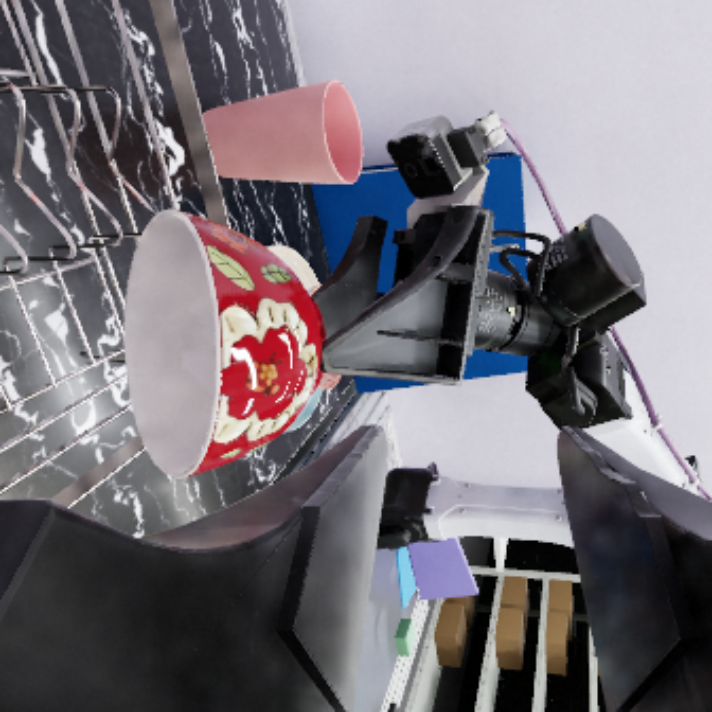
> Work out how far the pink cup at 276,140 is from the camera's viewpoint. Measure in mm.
511 mm
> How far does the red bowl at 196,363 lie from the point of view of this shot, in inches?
12.8 in
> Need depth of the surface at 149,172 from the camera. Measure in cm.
49.8 cm
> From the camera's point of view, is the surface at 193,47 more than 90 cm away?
no
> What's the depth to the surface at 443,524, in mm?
609 mm
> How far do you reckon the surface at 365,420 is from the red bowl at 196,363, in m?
0.603 m
